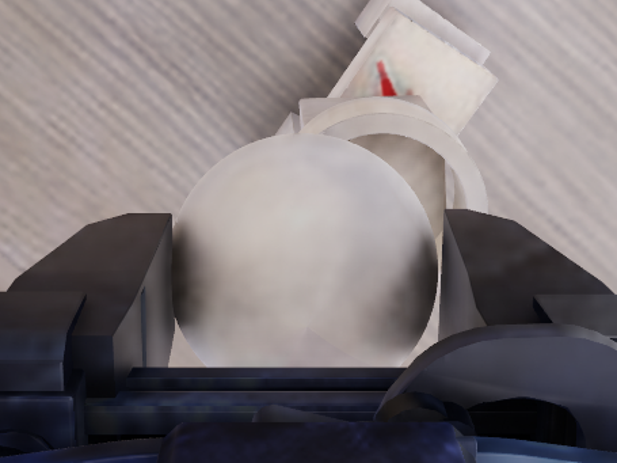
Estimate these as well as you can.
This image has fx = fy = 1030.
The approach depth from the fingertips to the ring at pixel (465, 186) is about 0.045 metres.
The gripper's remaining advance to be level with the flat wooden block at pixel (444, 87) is 0.092 metres.
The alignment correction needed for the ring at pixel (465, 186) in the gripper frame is 0.033 metres to the right and 0.002 metres up.
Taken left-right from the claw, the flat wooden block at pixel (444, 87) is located 0.037 metres to the right.
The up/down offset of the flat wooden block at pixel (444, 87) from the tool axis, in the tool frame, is 0.013 metres up.
